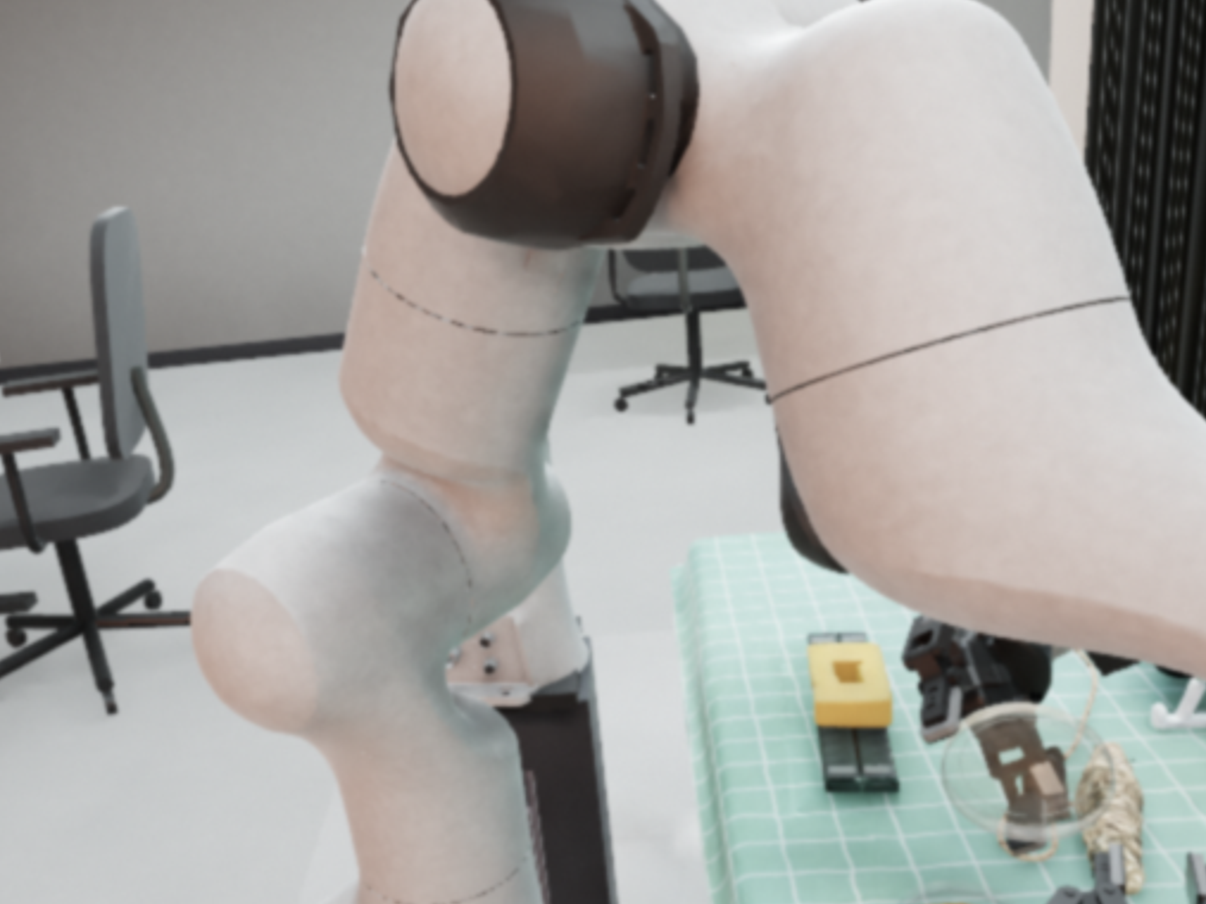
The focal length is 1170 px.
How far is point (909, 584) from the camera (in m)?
0.34
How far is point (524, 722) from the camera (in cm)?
120.2
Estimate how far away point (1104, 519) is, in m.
0.31
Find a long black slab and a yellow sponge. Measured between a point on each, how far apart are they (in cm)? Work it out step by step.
Long black slab: at (867, 752), depth ≈ 101.5 cm
Yellow sponge: at (843, 667), depth ≈ 110.9 cm
Gap across the image ≈ 6.2 cm
Depth gap = 110.9 - 101.5 = 9.4 cm
Total distance = √(gap across the image² + depth gap²) = √(6.2² + 9.4²) = 11.3 cm
